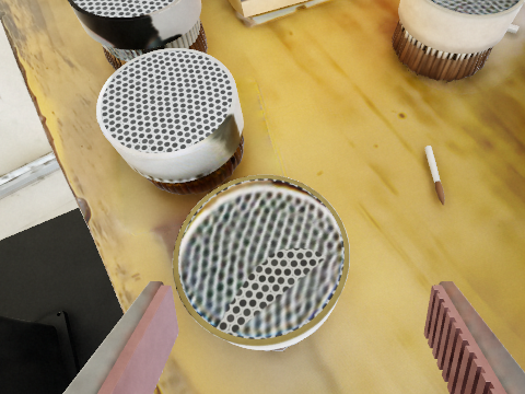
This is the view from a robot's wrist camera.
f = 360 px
Report the distance point (116, 46) lies ahead of the fingertips along the gripper's heading. Give it in cm. Tell me briefly.
16.1 centimeters along the approach axis.

Alignment to point (116, 46), two components please: lateral and vertical. Give it in cm. Tell me briefly.
Shift it 12.7 centimeters to the left and 7.9 centimeters up.

Say whether the arm needs to shift left or right to align with point (83, 14). Tell me briefly.
I'm going with left.

how much up/down does the arm need to go, in the gripper's frame, to face point (83, 14) straight on
Give it in cm. Tell me briefly.
Moving 9.7 centimeters up aligns it.

How far past the fingertips, in the pointing direction, is point (83, 14)? Give it in cm. Tell me briefly.
About 15.1 centimeters.

